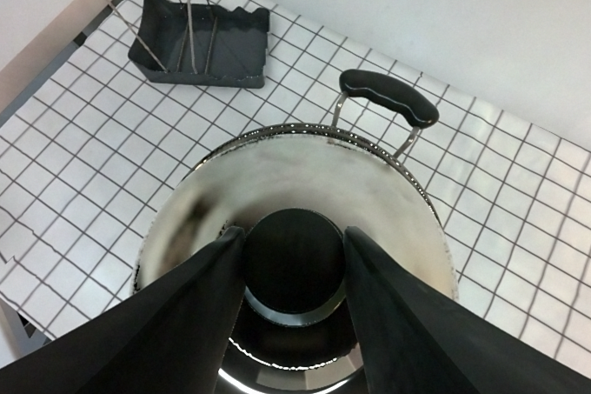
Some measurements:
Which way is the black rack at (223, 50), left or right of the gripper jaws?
left
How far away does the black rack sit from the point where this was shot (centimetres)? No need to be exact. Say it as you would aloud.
thirty-three centimetres
